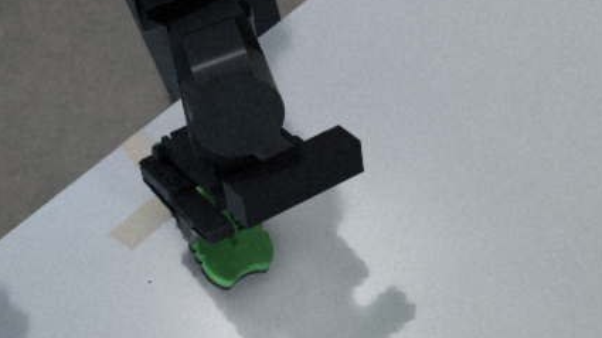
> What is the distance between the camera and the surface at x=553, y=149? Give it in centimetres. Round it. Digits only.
102
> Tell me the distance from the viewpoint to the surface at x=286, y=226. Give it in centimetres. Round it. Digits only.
102
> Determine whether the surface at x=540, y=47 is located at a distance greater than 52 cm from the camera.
yes
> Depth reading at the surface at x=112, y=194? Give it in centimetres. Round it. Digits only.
105
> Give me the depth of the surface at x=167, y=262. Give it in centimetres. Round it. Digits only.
102
